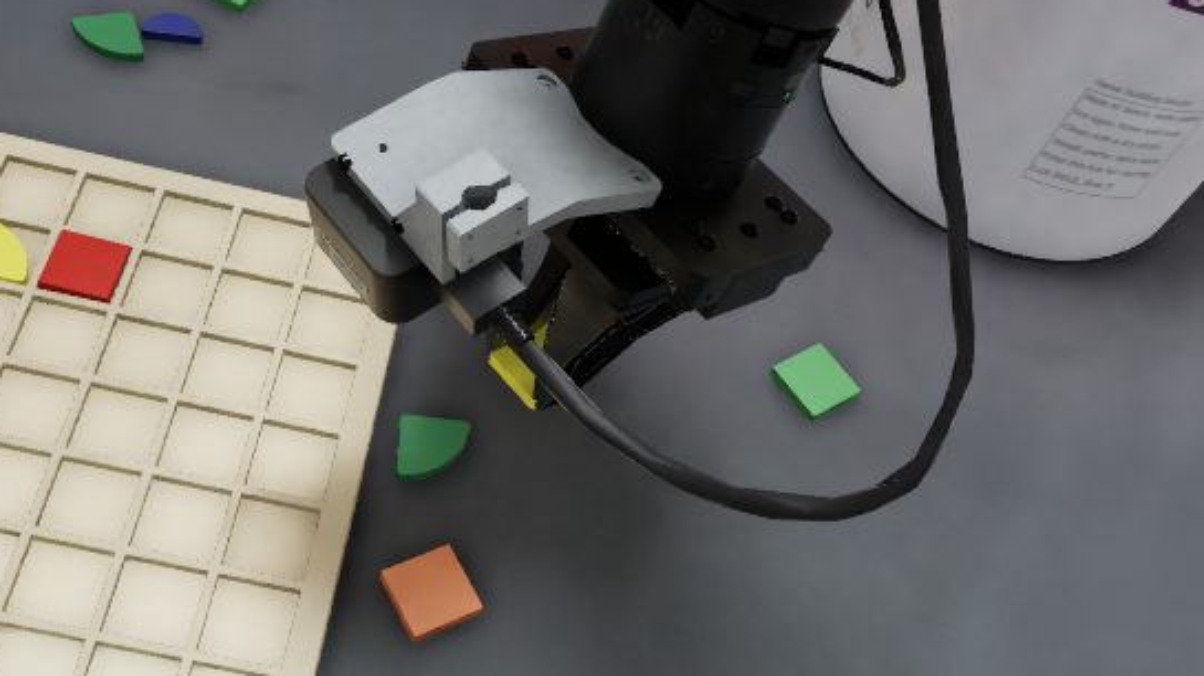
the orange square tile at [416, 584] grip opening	26mm
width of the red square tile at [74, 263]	26mm
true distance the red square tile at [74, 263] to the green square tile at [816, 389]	277mm
